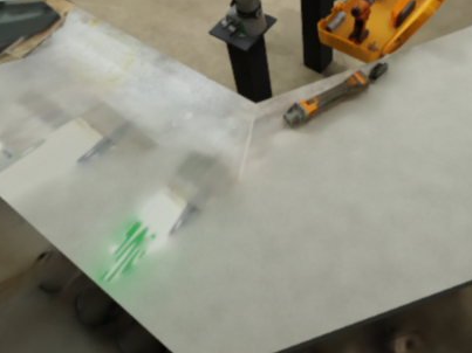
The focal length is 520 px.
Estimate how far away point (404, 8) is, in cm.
237.4
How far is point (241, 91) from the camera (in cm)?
288.3
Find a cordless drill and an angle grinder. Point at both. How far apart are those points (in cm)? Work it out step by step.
Cordless drill: at (366, 1), depth ≈ 226.8 cm
Angle grinder: at (312, 105), depth ≈ 191.8 cm
Difference in the image plane ≈ 57.2 cm
Depth difference = 226.8 − 191.8 = 35.0 cm
Total distance = √(difference in the image plane² + depth difference²) = √(57.2² + 35.0²) = 67.1 cm
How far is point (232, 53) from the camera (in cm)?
263.0
